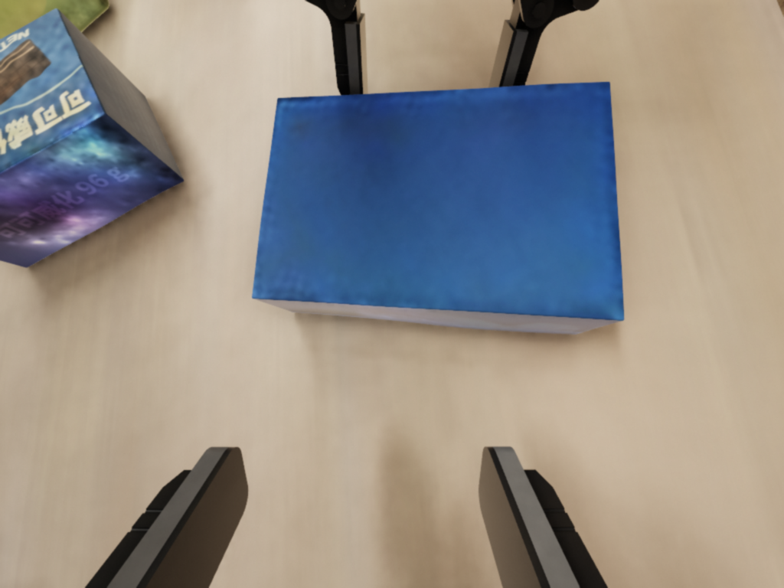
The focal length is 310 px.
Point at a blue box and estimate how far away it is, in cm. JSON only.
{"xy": [439, 241], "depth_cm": 13.5}
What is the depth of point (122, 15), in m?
0.247
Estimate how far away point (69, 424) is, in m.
0.187
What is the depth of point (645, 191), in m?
0.168
